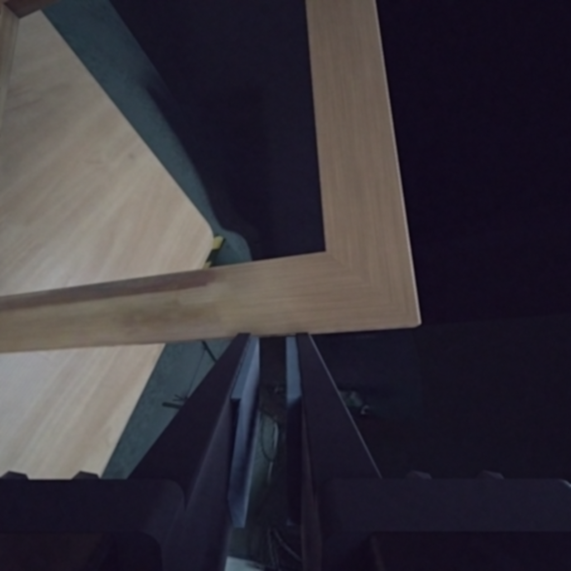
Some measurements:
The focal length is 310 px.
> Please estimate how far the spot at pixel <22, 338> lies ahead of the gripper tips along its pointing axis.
30 millimeters
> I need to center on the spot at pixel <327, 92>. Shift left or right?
right
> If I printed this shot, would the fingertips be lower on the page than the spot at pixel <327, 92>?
yes
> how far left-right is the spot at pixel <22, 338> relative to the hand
left 105 millimeters
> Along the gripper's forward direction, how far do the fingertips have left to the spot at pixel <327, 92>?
24 millimeters
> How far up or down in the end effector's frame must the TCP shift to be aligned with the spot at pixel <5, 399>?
down 74 millimeters
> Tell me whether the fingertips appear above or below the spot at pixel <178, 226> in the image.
below
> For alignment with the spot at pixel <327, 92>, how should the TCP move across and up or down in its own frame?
right 18 millimeters; up 95 millimeters
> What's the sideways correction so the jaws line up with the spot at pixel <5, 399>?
left 205 millimeters
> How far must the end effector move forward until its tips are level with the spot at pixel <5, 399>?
124 millimeters
